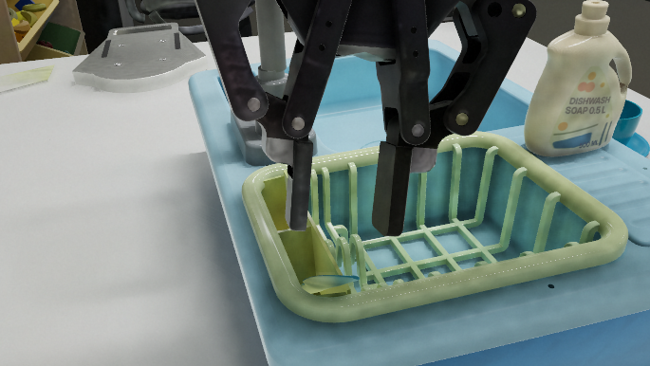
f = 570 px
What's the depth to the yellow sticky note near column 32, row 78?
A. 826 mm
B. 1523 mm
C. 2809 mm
A

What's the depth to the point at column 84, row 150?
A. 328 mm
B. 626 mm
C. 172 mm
B

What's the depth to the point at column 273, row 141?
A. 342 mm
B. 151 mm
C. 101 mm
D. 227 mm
D

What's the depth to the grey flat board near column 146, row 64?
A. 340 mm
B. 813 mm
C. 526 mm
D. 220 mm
B

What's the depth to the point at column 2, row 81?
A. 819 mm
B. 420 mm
A

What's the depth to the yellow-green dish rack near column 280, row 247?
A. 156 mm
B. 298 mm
B

